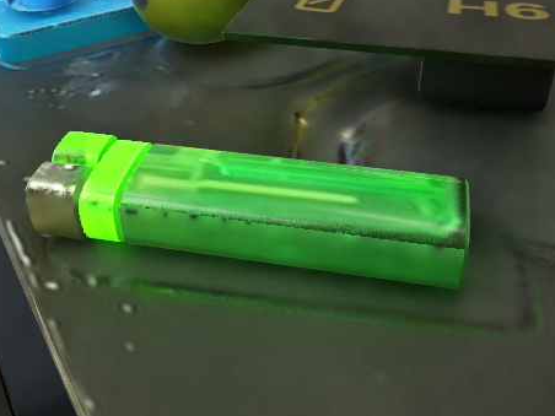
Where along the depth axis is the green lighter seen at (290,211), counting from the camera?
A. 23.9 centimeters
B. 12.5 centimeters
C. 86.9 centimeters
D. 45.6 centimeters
B. 12.5 centimeters
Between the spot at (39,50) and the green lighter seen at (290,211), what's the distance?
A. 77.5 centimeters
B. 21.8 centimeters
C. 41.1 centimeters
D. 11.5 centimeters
D. 11.5 centimeters
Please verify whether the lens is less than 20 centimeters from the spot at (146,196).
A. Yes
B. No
A. Yes
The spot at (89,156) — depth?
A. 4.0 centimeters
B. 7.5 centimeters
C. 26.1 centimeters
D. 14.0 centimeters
D. 14.0 centimeters
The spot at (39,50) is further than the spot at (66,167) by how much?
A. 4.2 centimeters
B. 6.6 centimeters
B. 6.6 centimeters
